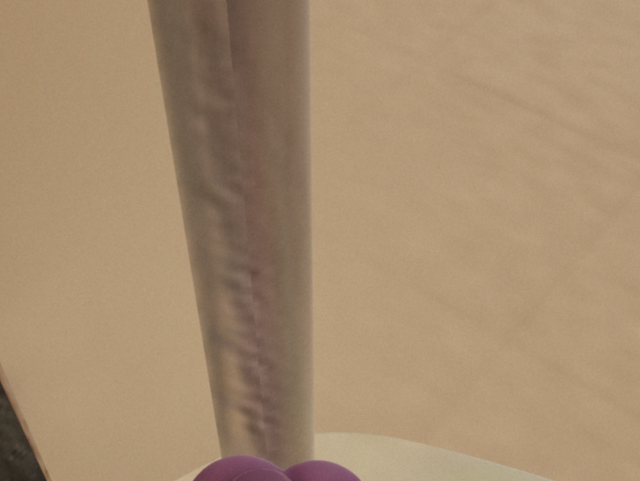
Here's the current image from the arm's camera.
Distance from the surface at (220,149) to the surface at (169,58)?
approx. 16 mm
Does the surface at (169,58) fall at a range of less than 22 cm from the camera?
yes
